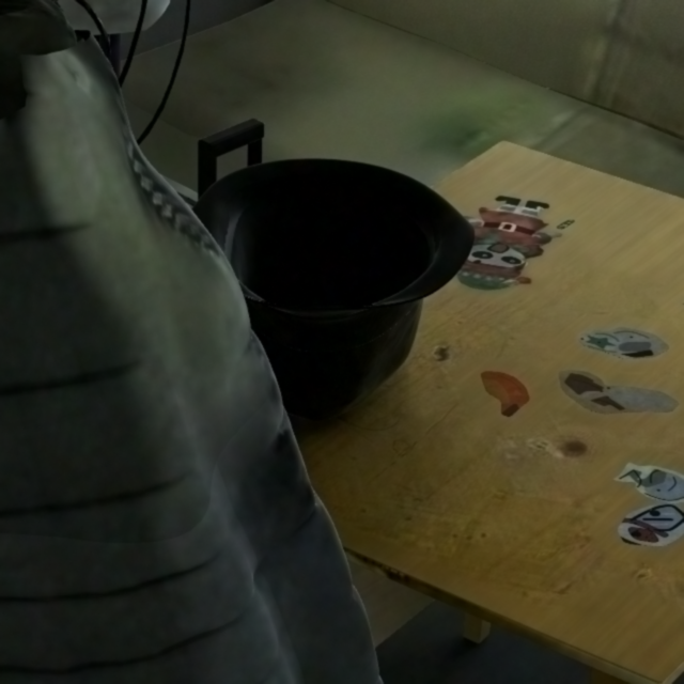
**Give the range difference of the spot at pixel [263, 111] relative to the spot at pixel [383, 501].**
5.8 ft

**How far are the spot at pixel [501, 277] and the spot at pixel [254, 299] from each other?**
1.2 ft

**Find the depth of the spot at pixel [379, 491].**
5.8 ft

**Compare the spot at pixel [542, 293] with the spot at pixel [65, 466]: which one is closer to the camera?**
The spot at pixel [65, 466]

**Let me know whether the spot at pixel [501, 277] is farther from the camera than 3 ft. Write 1 for yes and 0 for no.**
1

**what depth is the spot at pixel [254, 299] at**
5.6 ft

